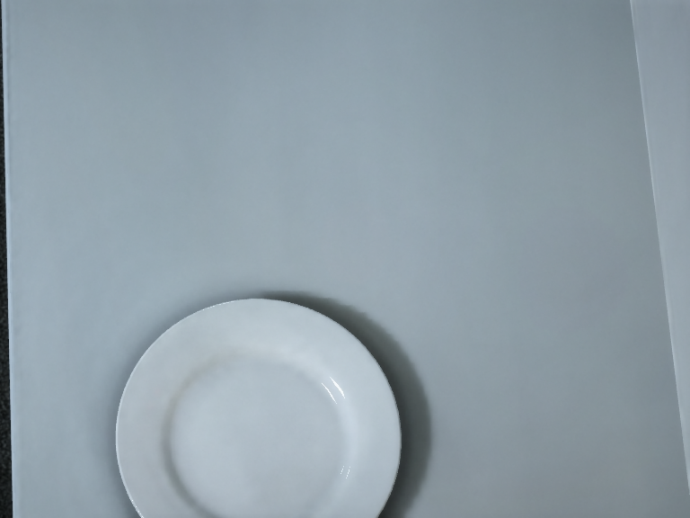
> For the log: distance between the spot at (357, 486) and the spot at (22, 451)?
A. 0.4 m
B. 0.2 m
B
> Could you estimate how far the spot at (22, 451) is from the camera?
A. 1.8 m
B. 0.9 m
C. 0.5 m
A
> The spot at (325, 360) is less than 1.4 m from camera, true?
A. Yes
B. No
B
